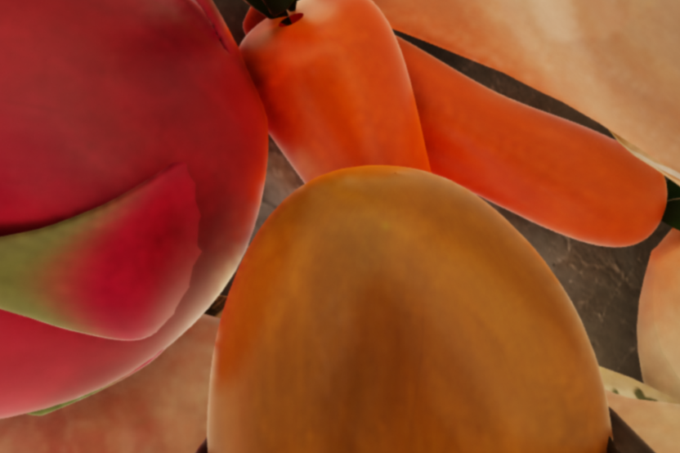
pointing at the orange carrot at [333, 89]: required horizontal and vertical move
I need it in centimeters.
left: 1.2 centimeters, up: 4.2 centimeters
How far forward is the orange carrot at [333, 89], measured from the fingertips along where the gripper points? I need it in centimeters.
about 4.6 centimeters
